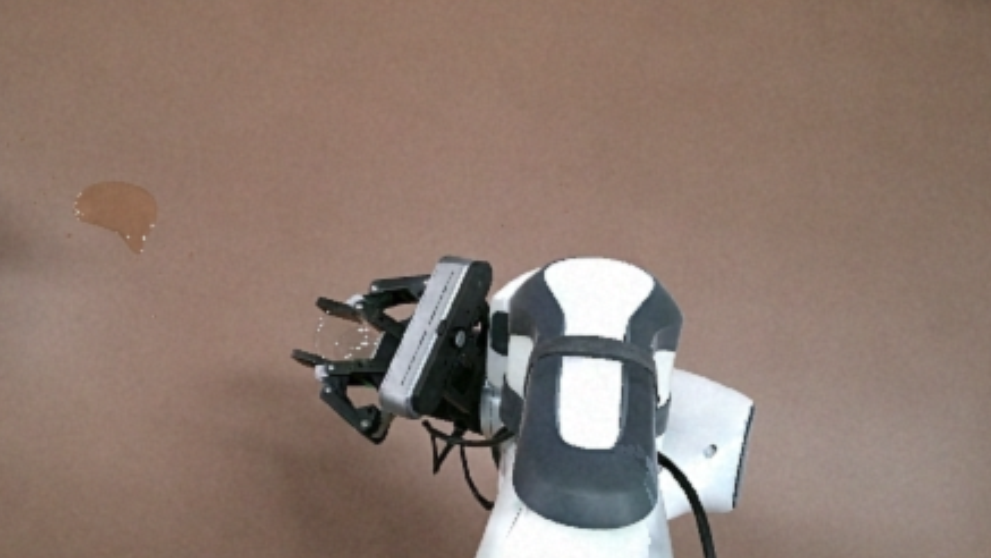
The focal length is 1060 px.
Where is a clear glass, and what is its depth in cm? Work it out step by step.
Pixel: (341, 323)
Edges: (319, 355), (367, 320)
Size in the image = sqrt((367 - 319)^2 + (355 - 320)^2) = 59 px
Real size: about 5.1 cm
Depth = focal length * real size / size in the image = 1060 * 5.1 / 59 = 91.6 cm
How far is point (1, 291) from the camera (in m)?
1.101
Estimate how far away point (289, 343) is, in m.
1.082
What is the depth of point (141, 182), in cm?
112.8
